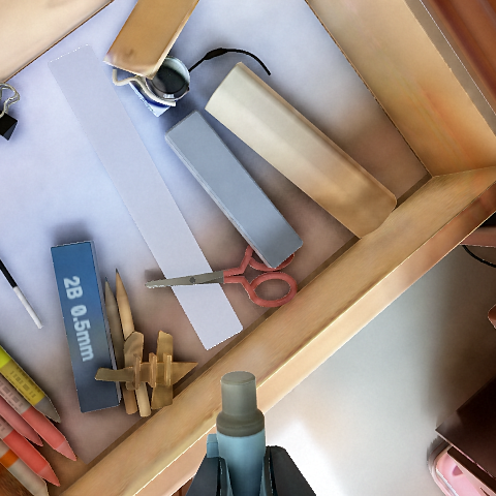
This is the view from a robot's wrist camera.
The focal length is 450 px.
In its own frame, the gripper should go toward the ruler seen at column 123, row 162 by 6.4 cm to the left and 3.4 cm up.
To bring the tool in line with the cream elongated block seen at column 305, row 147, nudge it right.
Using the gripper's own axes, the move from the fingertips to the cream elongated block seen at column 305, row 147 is 4.5 cm to the right, 4.4 cm up and 19.4 cm forward.
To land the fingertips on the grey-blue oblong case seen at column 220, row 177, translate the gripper 0.4 cm to the left, 2.6 cm up and 20.1 cm forward.
